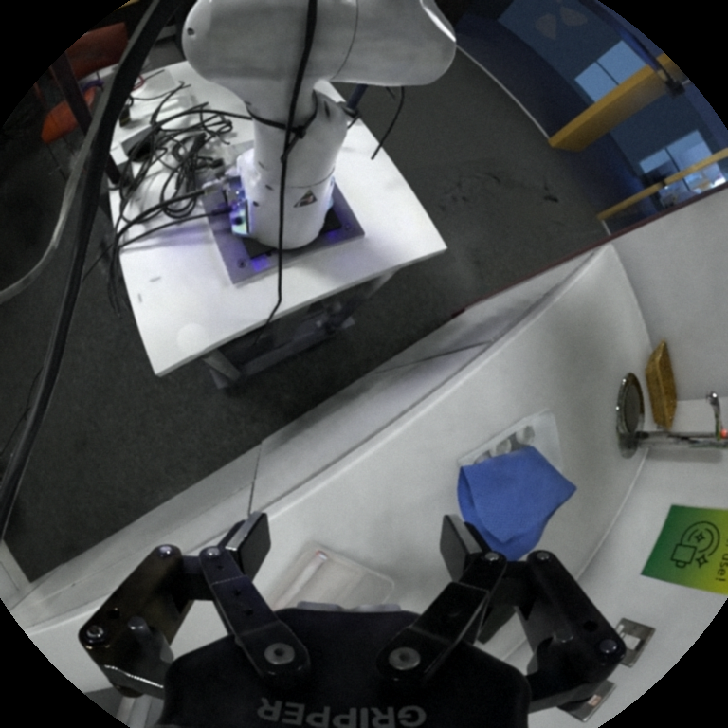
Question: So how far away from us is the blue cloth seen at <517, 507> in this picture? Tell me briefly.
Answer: Depth: 28.2 cm.

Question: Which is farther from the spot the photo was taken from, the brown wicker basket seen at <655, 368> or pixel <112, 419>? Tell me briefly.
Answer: Pixel <112, 419> sits farther back.

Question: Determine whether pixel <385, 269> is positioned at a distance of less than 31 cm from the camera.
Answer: no

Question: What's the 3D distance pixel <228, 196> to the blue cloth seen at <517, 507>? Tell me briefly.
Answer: Approximately 62.1 cm.

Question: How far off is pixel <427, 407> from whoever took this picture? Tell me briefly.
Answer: Estimated at 35.4 cm.

